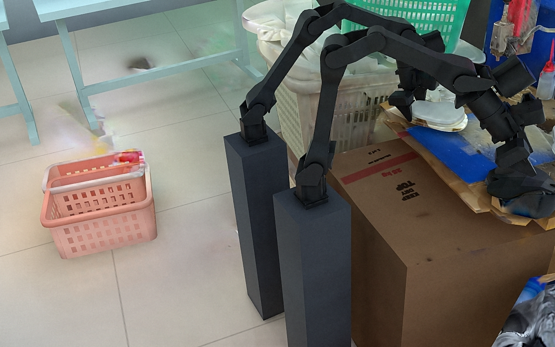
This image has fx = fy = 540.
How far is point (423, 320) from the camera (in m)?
1.355
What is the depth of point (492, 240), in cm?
128.0
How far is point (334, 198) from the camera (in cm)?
130.6
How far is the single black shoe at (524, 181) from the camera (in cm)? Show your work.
Actual span ≈ 15.1 cm
Opposite edges: (486, 186), (552, 178)
Apparent span = √((552 - 486)² + (186 - 178)²) = 66 px
Depth = focal length × actual span / apparent span = 540 × 15.1 / 66 = 123.5 cm
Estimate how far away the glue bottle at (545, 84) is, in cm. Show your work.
Actual span ≈ 9.3 cm
Opposite edges: (543, 99), (549, 69)
Apparent span = √((549 - 543)² + (99 - 69)²) = 31 px
Depth = focal length × actual span / apparent span = 540 × 9.3 / 31 = 162.0 cm
